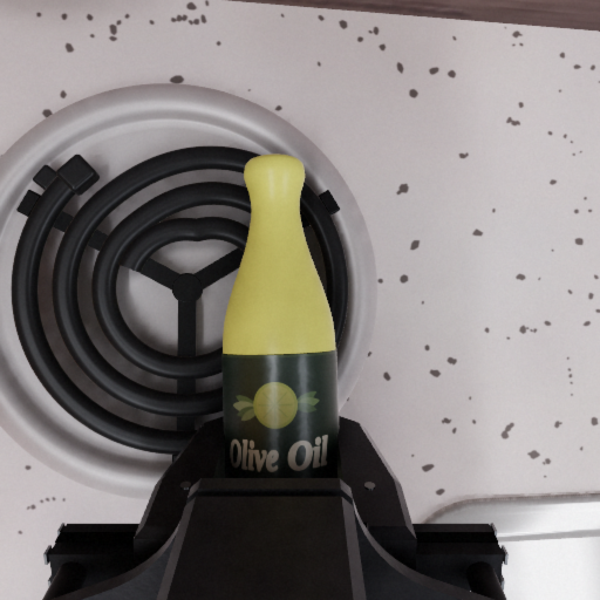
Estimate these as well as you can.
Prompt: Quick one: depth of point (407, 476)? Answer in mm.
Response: 195 mm, roughly.

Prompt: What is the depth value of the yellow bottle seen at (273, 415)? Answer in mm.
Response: That's 140 mm.

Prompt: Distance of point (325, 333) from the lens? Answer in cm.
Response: The camera is 14.8 cm from point (325, 333).

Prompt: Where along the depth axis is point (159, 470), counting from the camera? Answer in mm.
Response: About 176 mm from the camera.

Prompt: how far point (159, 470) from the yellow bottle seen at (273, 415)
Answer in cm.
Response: Close to 5.8 cm.

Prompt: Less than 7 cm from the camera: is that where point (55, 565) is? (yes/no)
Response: no

